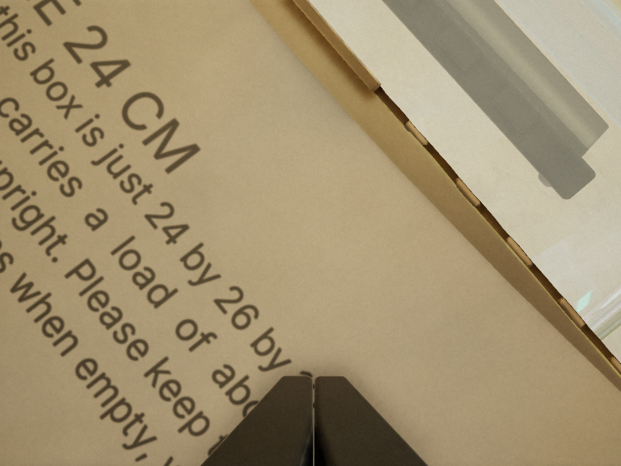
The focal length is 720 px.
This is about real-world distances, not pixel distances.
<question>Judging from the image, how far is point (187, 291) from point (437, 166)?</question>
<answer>Roughly 4.5 centimeters.</answer>
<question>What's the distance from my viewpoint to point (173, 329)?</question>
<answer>Roughly 11.2 centimeters.</answer>
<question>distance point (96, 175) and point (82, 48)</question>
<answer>Roughly 2.2 centimeters.</answer>
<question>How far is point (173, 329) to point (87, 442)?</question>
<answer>Roughly 2.1 centimeters.</answer>
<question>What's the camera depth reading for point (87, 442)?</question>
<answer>Roughly 10.8 centimeters.</answer>
